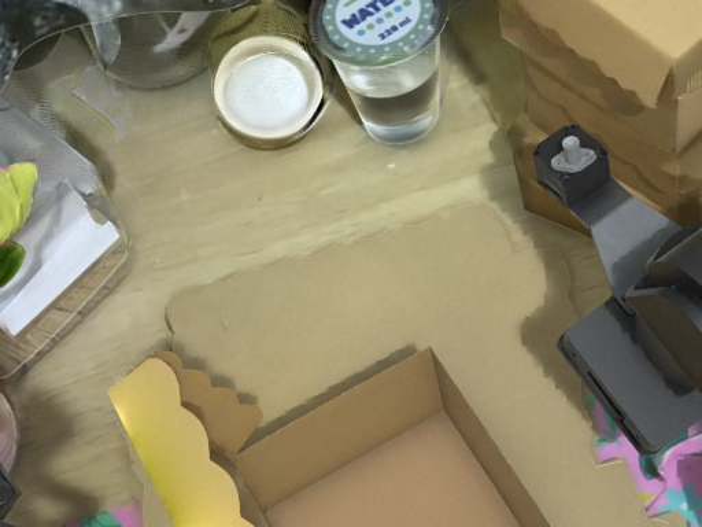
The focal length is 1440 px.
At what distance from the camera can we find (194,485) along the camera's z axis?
562 millimetres

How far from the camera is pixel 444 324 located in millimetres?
789

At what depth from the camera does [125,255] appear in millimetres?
845

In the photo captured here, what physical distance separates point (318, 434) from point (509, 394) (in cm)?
11.2

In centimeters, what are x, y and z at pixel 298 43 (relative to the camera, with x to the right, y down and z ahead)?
(-3.1, -13.0, 85.2)

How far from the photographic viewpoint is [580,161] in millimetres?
633

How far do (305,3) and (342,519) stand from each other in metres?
0.33

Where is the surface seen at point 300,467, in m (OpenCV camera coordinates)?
(-0.025, 0.103, 0.730)

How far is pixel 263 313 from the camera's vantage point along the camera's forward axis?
0.81 m

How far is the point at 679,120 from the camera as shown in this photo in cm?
63.5

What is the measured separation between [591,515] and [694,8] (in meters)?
0.26

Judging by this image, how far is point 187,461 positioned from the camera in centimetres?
56.7

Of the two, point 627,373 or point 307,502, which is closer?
point 627,373

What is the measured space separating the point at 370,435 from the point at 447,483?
4.6 centimetres

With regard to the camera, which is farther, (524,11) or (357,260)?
(357,260)

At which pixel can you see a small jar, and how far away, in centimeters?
[233,30], 86.4 centimeters

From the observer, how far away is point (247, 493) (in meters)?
0.67

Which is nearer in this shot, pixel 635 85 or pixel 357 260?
pixel 635 85
